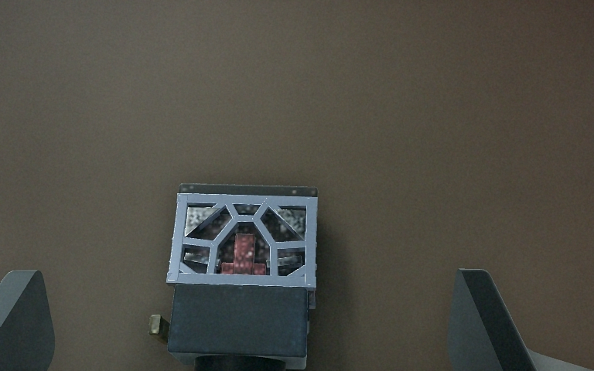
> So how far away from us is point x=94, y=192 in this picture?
181 mm
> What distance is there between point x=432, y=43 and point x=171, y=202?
91 mm
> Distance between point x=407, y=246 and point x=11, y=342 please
104 mm
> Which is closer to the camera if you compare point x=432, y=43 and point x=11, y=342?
point x=11, y=342
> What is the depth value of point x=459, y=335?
131 mm
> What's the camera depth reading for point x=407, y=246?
179 mm
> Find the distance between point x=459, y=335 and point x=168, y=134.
100 mm
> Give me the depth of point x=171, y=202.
181 mm
